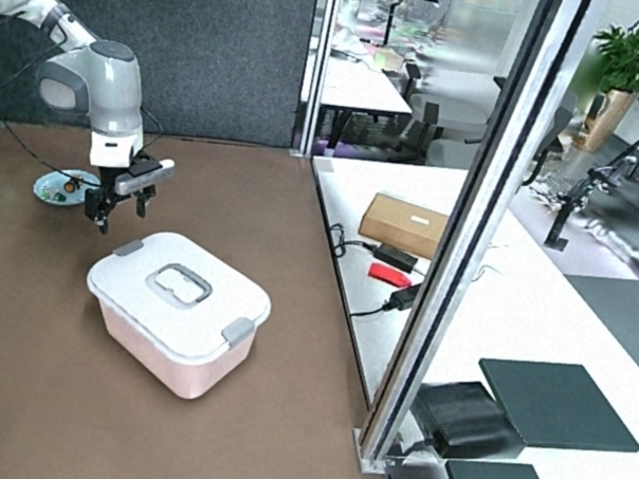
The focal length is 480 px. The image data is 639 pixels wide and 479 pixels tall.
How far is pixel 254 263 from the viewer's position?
1242mm

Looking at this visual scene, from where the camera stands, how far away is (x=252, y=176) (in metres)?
1.61

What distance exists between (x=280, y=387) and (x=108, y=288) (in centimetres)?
38.5

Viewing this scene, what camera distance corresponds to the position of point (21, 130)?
158.1 cm

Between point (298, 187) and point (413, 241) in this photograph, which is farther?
point (298, 187)

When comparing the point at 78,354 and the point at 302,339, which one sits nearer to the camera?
the point at 78,354

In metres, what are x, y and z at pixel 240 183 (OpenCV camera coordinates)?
(-0.264, -0.183, 1.559)

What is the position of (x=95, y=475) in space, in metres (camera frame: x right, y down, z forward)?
(-0.359, 0.379, 0.738)

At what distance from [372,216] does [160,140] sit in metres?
0.84

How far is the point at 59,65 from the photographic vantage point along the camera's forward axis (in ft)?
2.40

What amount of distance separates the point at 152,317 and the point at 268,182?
0.85 meters

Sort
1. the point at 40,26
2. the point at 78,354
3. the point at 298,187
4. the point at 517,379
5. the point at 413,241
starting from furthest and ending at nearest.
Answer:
the point at 298,187, the point at 413,241, the point at 517,379, the point at 78,354, the point at 40,26

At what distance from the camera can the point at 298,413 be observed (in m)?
0.92

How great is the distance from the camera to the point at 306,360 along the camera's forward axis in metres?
1.02

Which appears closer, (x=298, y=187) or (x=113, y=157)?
(x=113, y=157)

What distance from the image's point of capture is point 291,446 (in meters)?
0.86

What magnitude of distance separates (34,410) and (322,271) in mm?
728

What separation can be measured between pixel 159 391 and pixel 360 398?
0.39 m

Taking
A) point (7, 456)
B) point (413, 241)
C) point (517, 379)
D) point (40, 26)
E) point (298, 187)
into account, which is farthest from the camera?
point (298, 187)

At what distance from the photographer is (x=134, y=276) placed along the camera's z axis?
0.89 m

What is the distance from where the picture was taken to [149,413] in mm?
843

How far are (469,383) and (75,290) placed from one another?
865 millimetres

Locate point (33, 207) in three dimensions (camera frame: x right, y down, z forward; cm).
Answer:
(-79.9, -8.7, 124.7)
